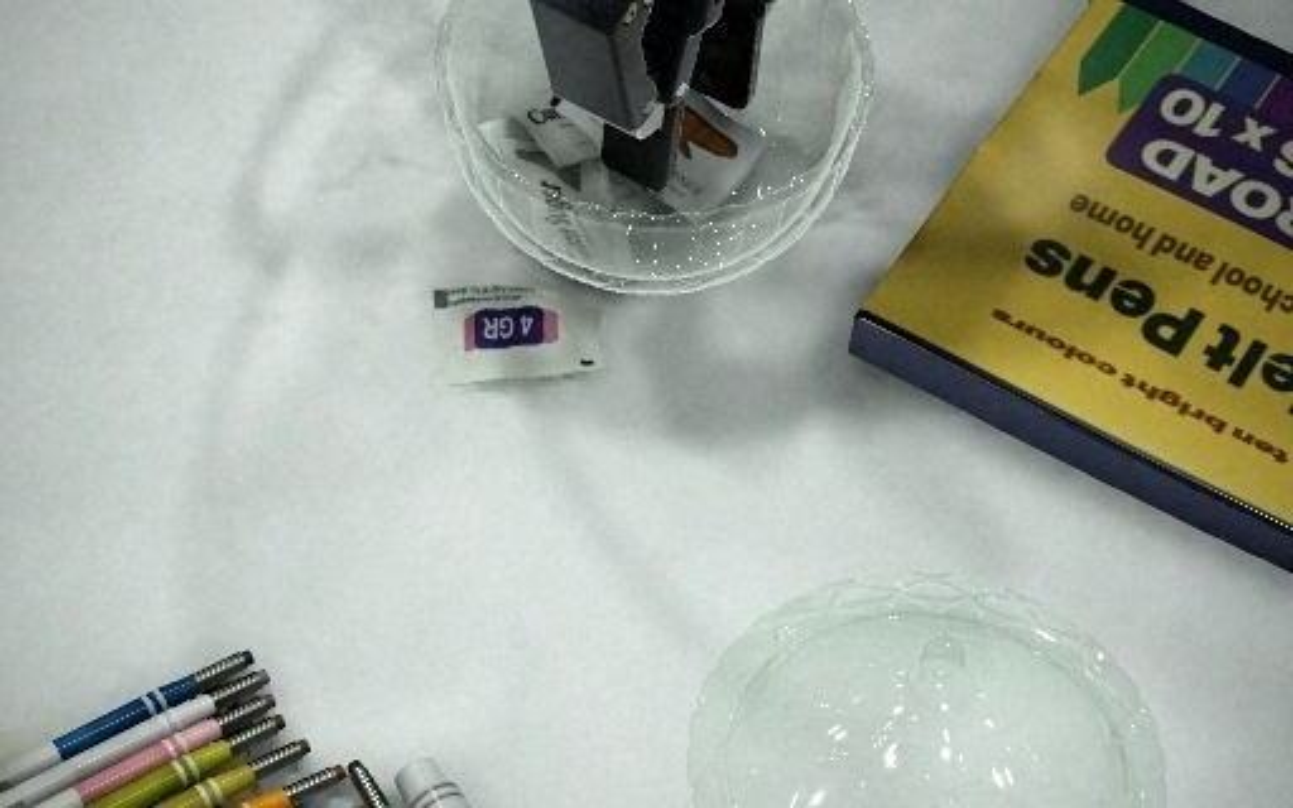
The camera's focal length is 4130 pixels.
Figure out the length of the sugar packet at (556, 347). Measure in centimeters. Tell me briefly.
Maybe 4.6 centimetres.
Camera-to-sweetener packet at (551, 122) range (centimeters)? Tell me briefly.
Roughly 118.3 centimetres.
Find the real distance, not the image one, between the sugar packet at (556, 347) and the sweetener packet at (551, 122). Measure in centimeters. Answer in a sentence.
They're about 7.2 centimetres apart.
